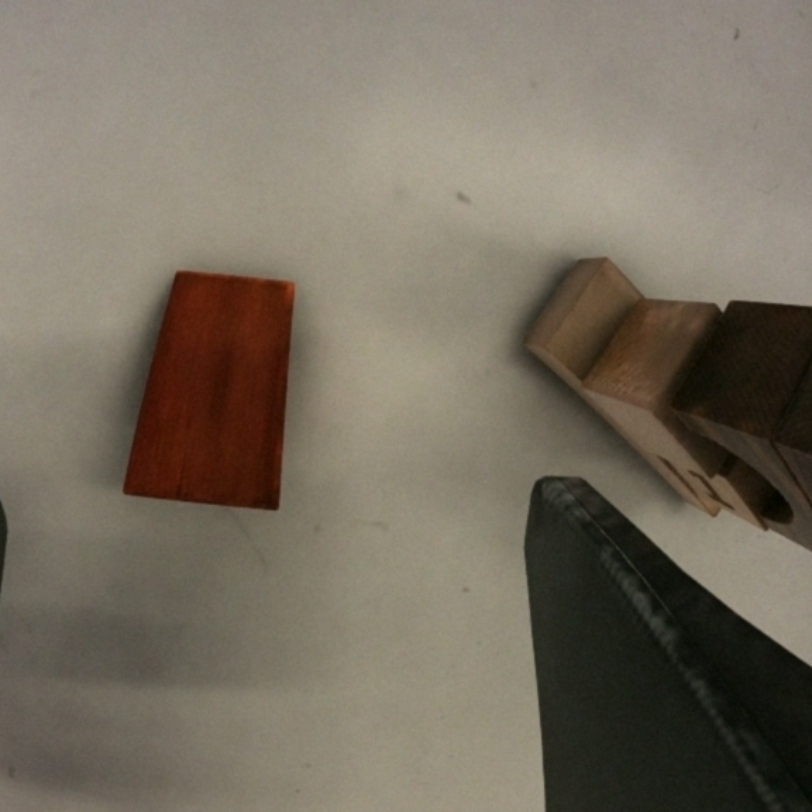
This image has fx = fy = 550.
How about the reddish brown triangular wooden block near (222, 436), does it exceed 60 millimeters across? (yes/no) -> no
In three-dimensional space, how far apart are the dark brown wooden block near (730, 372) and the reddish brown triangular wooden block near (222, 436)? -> 102 millimeters
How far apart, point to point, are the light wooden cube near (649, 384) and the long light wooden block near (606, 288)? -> 33 millimeters
